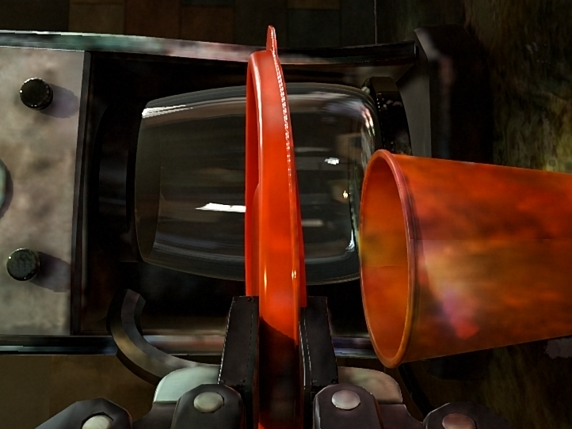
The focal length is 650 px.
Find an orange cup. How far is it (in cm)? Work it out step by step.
Pixel: (570, 251)
Opposite edges: (480, 163), (514, 344)
Apparent span = √((514 − 480)² + (344 − 163)²) = 184 px
Actual span ≈ 6.3 cm
Distance from the camera = focal length × actual span / apparent span = 650 × 6.3 / 184 = 22.3 cm
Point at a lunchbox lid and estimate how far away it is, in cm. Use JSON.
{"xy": [273, 239], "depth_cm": 15.2}
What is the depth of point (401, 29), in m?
0.53
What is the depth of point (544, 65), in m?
0.29
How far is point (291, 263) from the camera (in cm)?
14.9
